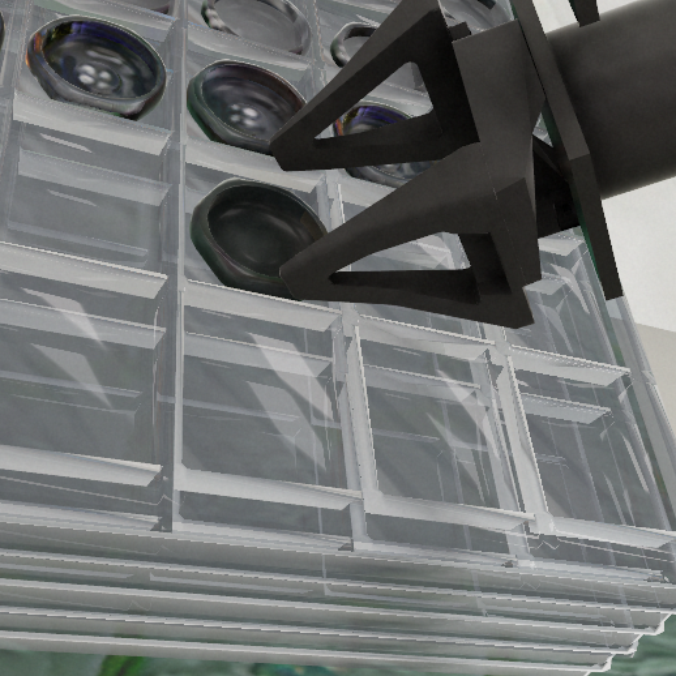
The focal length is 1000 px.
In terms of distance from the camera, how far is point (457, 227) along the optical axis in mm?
288

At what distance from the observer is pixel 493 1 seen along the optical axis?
0.546 m

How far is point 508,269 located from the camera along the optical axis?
0.983ft

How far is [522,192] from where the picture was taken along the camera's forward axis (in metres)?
0.277

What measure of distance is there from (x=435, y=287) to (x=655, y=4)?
10.9 cm

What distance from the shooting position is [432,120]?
14.63 inches

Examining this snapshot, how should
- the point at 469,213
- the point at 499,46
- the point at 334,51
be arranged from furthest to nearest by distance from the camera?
the point at 334,51
the point at 499,46
the point at 469,213

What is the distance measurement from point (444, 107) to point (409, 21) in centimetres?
3.7

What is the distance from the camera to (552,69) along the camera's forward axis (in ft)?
0.957

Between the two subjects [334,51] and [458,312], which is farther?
[334,51]

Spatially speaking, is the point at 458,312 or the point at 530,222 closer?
the point at 530,222

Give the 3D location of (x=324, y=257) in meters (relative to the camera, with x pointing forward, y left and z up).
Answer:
(0.313, 0.004, 0.025)

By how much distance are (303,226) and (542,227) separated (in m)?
0.089

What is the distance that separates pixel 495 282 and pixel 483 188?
4.5 cm

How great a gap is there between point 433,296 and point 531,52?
0.265 ft

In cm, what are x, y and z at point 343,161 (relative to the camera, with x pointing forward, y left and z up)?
(36.6, -0.2, 6.5)

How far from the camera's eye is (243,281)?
0.335 meters

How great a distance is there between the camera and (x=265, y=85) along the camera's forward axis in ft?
1.357

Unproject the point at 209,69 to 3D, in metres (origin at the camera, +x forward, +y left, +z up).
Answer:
(0.396, 0.051, 0.106)

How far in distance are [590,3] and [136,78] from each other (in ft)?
0.613

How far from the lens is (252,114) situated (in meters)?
0.403

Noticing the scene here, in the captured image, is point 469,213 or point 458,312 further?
point 458,312

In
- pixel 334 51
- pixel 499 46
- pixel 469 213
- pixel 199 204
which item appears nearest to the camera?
pixel 469 213
